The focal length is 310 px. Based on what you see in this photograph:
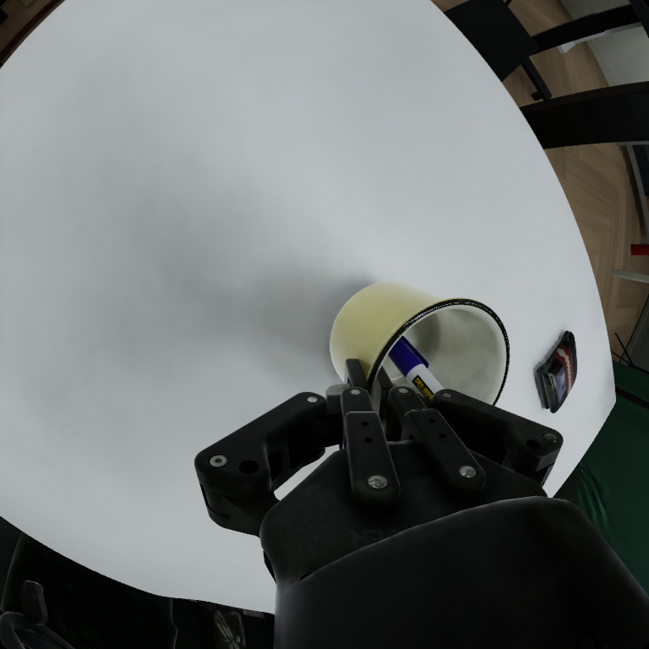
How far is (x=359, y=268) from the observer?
0.817 feet

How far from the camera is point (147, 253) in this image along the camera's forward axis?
197 mm

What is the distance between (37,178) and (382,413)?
11.48 inches

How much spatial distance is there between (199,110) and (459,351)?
25.8 centimetres

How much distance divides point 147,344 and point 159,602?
506mm

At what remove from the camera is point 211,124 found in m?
0.185

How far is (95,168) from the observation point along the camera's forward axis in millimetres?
166

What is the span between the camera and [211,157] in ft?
0.633

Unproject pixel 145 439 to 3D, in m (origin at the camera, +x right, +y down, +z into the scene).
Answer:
(-0.157, 0.101, 0.231)

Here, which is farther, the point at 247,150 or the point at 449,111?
the point at 449,111

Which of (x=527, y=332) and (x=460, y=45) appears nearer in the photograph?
(x=460, y=45)

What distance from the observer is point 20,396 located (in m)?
0.183

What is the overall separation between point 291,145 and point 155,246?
0.408 feet

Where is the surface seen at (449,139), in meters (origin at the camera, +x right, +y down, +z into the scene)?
(0.117, -0.173, 0.242)

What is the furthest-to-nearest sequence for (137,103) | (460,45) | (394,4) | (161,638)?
(161,638) > (460,45) > (394,4) > (137,103)

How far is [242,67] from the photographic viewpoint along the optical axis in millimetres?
177

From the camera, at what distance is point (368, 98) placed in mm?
211
